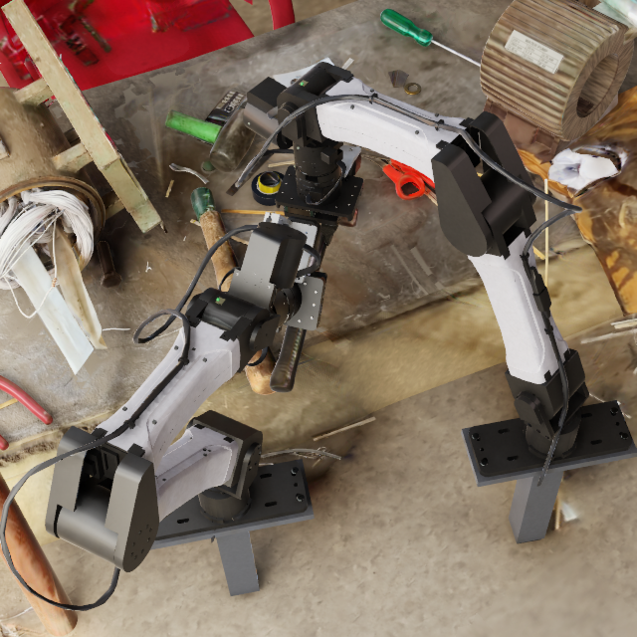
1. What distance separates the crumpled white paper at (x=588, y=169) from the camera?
roughly 1.71 metres
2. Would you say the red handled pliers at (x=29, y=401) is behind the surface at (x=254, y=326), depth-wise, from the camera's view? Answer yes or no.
yes
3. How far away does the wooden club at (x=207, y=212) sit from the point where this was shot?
roughly 1.68 metres
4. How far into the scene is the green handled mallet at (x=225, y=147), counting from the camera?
roughly 1.75 metres
